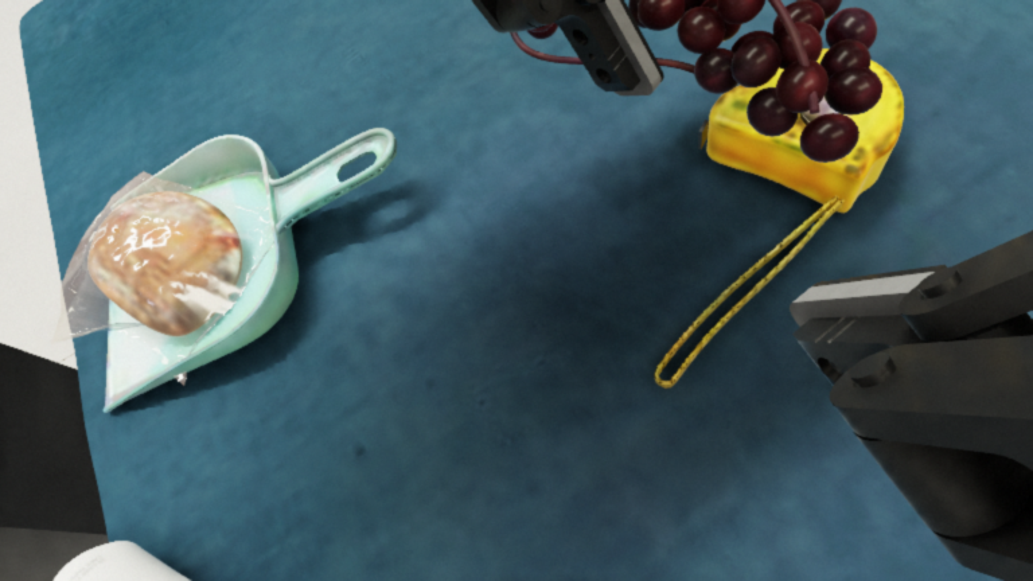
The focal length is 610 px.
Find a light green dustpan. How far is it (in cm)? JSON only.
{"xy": [131, 367], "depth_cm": 34.7}
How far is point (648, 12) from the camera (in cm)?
22.0
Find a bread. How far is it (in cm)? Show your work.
Position in the image: (145, 244)
Edges: (75, 251), (239, 297)
Span in pixels = √((239 - 75)² + (297 - 251)²) = 170 px
Physical span ≈ 9.5 cm
Distance from the camera = focal length × physical span / span in pixels = 610 × 9.5 / 170 = 34.1 cm
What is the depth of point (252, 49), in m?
0.446
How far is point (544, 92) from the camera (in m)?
0.365
